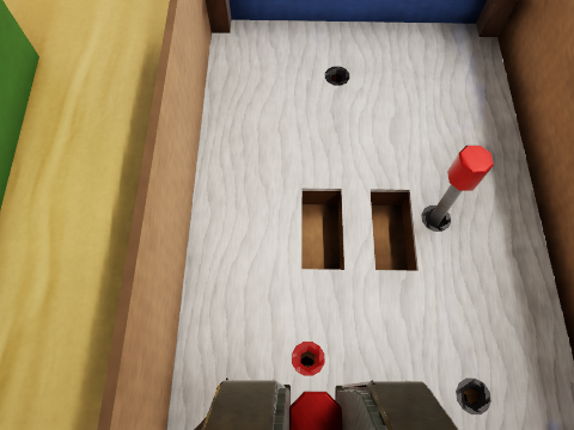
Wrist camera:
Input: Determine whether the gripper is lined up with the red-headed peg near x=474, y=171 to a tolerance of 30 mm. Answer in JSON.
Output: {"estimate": false}
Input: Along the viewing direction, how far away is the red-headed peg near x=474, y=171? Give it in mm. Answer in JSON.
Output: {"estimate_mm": 125}
